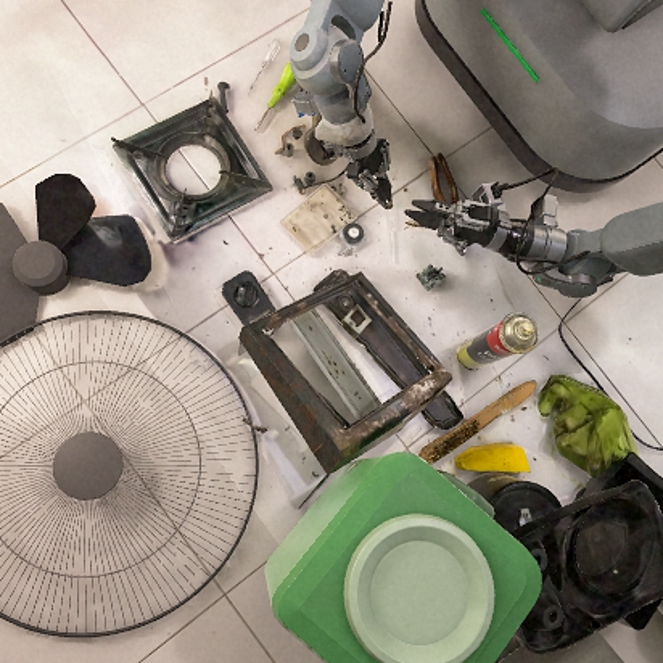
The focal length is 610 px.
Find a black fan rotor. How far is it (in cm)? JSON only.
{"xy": [52, 261], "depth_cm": 104.6}
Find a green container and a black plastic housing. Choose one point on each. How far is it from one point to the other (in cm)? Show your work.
Green container: pixel (358, 560), depth ≈ 71.4 cm
Black plastic housing: pixel (621, 533), depth ≈ 105.8 cm
Difference in the image plane ≈ 47.6 cm
Depth difference = 105.8 − 71.4 = 34.4 cm
Total distance = √(difference in the image plane² + depth difference²) = √(47.6² + 34.4²) = 58.7 cm
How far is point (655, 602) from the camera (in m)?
1.050
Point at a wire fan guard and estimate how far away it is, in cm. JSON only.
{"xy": [74, 465], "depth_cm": 97.5}
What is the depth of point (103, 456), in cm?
98.4
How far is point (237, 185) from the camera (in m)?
1.171
